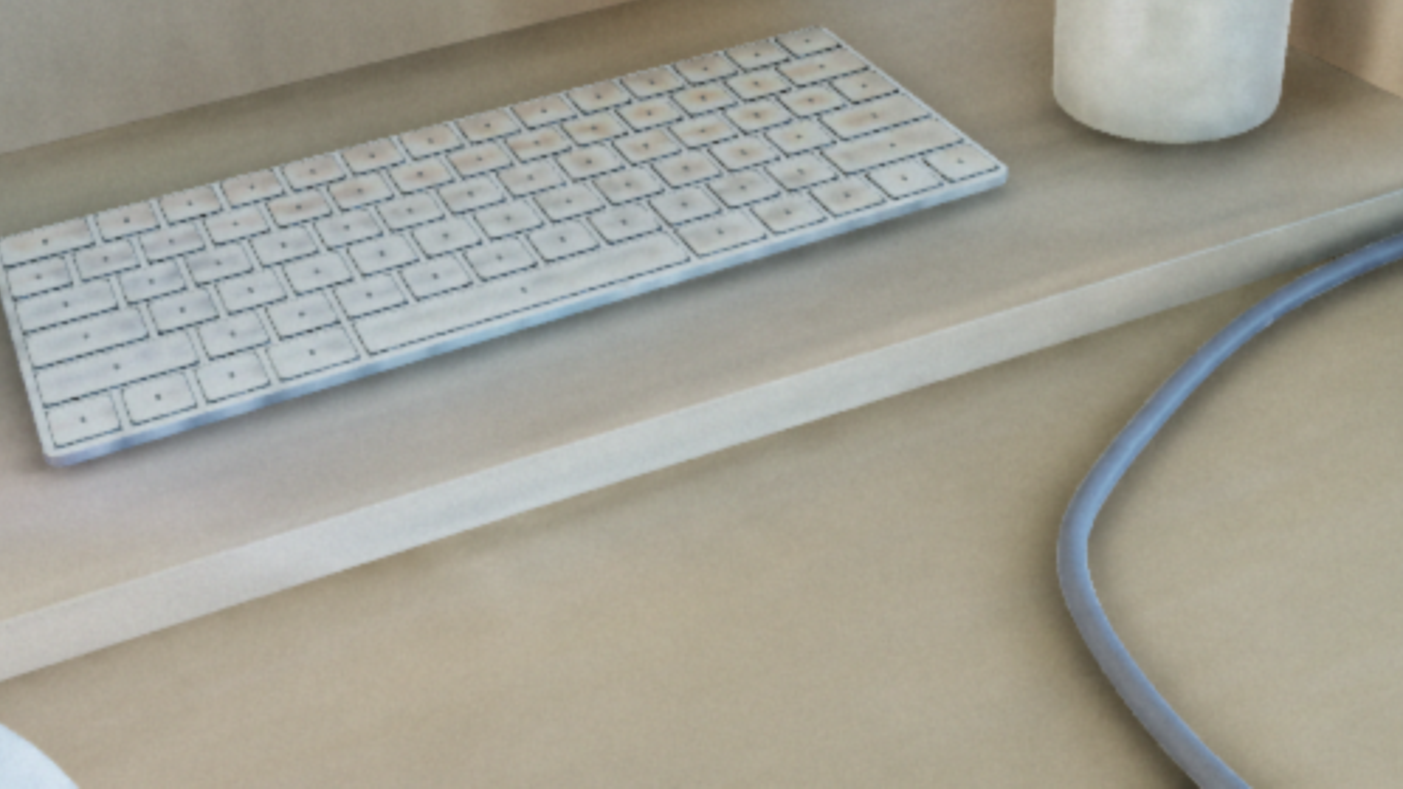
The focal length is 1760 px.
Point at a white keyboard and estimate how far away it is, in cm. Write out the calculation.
Position in the image: (362, 277)
Opposite edges: (17, 356), (926, 106)
Size in the image = sqrt((926 - 17)^2 + (356 - 106)^2) = 943 px
Actual size: about 27.1 cm
Depth = focal length * actual size / size in the image = 1760 * 27.1 / 943 = 50.6 cm
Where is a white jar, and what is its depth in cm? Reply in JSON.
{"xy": [1184, 52], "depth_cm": 49.6}
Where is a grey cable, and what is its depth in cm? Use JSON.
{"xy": [1133, 683], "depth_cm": 35.2}
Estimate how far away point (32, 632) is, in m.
0.38
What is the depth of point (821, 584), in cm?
39.4
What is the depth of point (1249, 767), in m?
0.34
